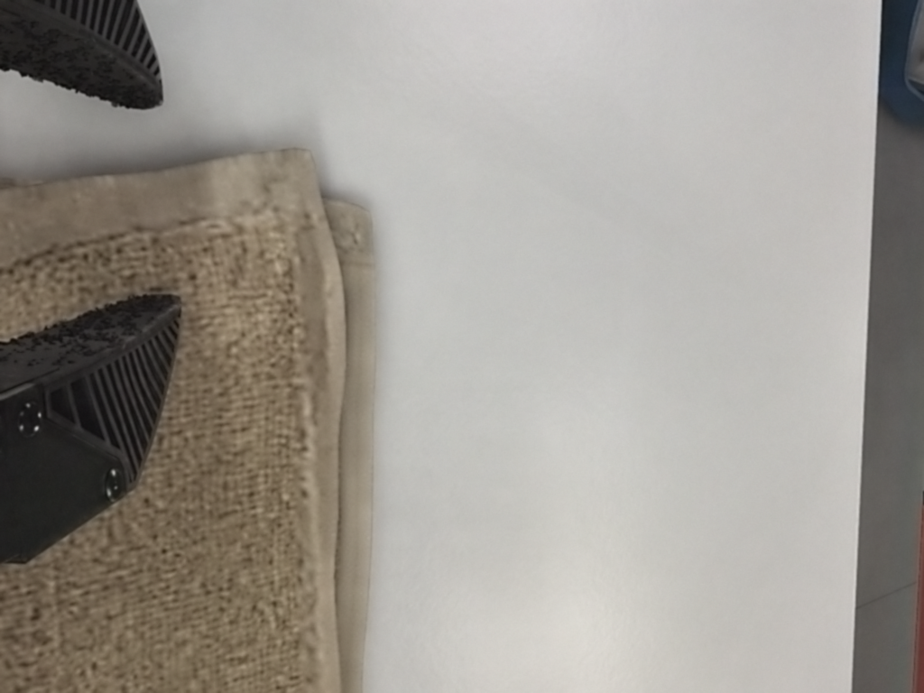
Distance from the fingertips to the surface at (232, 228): 3.1 cm.
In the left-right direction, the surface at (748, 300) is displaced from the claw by 16.5 cm to the right.
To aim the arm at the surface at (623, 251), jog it 11.3 cm to the right and 1.8 cm down.
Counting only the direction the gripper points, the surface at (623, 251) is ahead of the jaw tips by 12.7 cm.
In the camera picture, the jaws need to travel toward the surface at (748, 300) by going down.
